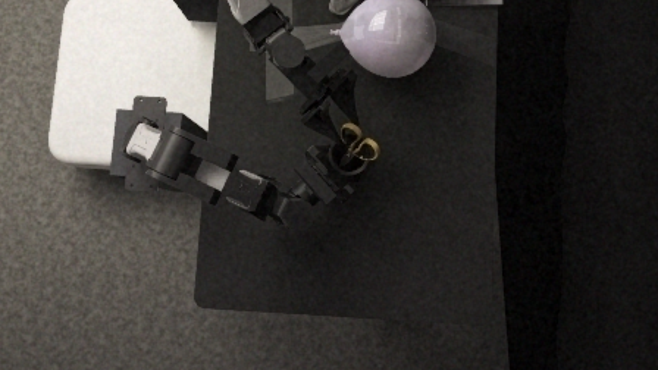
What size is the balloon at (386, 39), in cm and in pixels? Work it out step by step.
True span ≈ 17.2 cm
Opposite edges: (361, 65), (422, 3)
Apparent span = sqrt((422 - 361)^2 + (65 - 3)^2) = 87 px
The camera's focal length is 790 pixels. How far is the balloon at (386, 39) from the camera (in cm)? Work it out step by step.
Distance = focal length * true span / apparent span = 790 * 17.2 / 87 = 156.2 cm
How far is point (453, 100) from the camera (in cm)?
165.7
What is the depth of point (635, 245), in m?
1.715
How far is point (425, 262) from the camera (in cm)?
160.1
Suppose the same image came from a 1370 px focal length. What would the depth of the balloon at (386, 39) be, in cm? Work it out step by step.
Distance = focal length * true span / apparent span = 1370 * 17.2 / 87 = 270.9 cm
